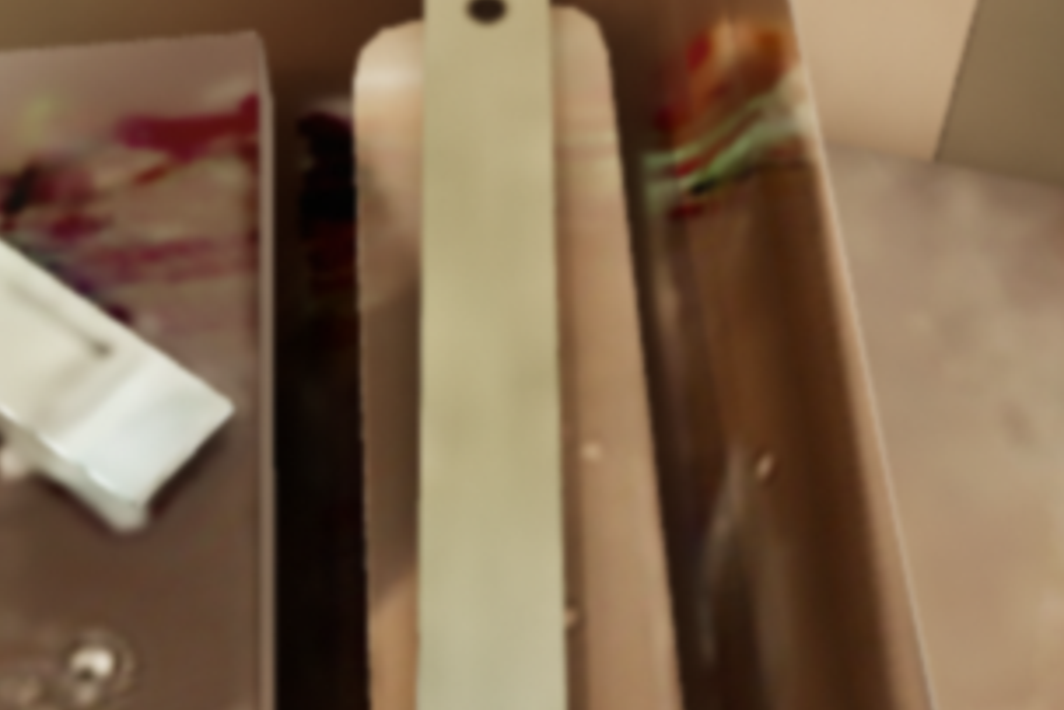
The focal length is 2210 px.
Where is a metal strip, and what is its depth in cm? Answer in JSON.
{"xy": [481, 571], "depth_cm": 30.5}
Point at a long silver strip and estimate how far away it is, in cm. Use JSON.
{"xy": [57, 341], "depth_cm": 32.2}
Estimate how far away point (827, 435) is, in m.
0.32
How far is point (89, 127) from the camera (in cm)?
34.6
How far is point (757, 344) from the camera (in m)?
0.34
